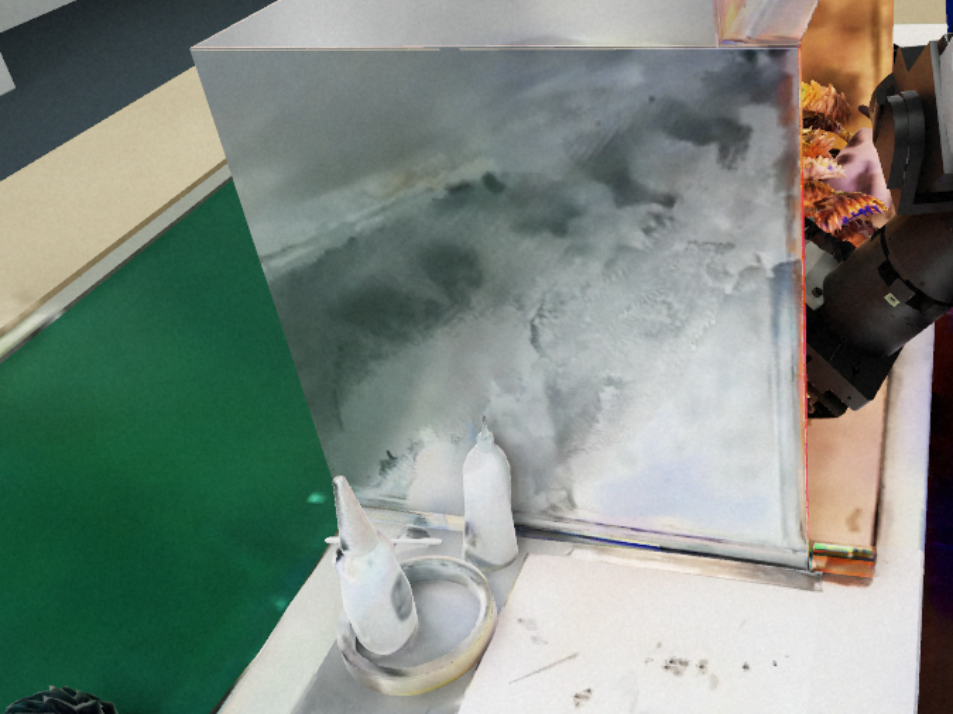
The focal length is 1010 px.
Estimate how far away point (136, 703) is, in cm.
54.4
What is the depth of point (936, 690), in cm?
134.7
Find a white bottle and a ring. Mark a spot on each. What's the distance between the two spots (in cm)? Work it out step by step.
White bottle: pixel (391, 627), depth: about 53.5 cm
Ring: pixel (377, 673), depth: about 51.8 cm
Gap in the image plane: about 1.9 cm
Depth gap = 53.5 - 51.8 = 1.7 cm
Total distance = sqrt(gap in the image plane^2 + depth gap^2) = sqrt(1.9^2 + 1.7^2) = 2.5 cm
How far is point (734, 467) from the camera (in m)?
0.534
